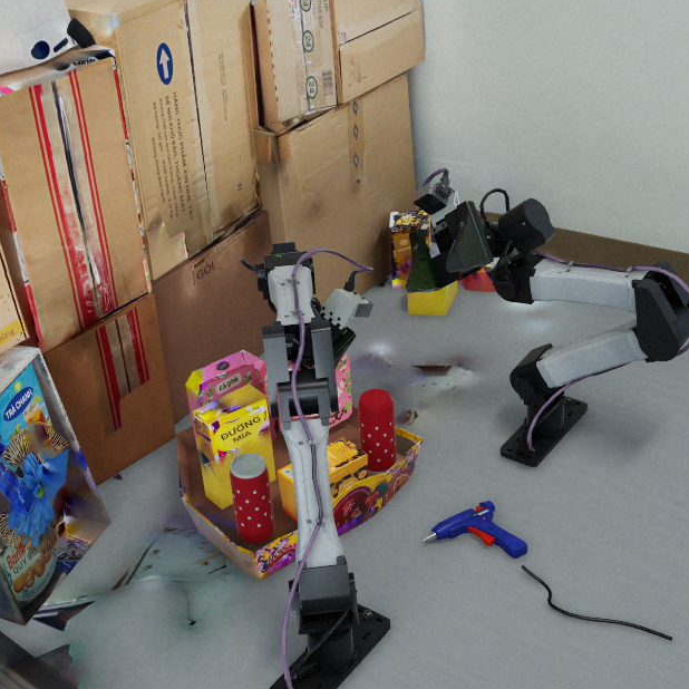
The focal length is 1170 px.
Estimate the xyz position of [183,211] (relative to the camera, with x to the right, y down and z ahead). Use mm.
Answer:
(-278, -230, 2008)

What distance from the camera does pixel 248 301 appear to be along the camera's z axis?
2.225 m

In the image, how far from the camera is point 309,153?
2.197 metres

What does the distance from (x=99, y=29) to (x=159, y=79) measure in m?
0.137

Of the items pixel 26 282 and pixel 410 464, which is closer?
pixel 26 282

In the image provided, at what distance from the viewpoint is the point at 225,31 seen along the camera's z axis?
198.9 centimetres

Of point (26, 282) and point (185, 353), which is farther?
point (185, 353)

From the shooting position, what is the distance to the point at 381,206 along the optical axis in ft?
8.044

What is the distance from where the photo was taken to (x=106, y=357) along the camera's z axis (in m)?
1.906

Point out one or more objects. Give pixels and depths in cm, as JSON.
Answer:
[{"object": "taped carton", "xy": [277, 49], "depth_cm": 208.1}, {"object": "blue glue gun", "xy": [510, 543], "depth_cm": 178.2}]

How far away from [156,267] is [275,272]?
1.185ft

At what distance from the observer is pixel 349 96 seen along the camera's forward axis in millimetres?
2229

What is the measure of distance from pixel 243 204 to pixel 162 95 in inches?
12.81

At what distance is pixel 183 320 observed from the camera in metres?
2.068

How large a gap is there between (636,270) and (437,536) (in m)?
0.506

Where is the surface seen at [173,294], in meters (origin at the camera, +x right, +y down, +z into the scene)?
(-0.298, -0.086, 2.025)

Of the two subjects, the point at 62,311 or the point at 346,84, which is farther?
the point at 346,84

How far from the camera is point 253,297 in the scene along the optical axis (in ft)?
7.340
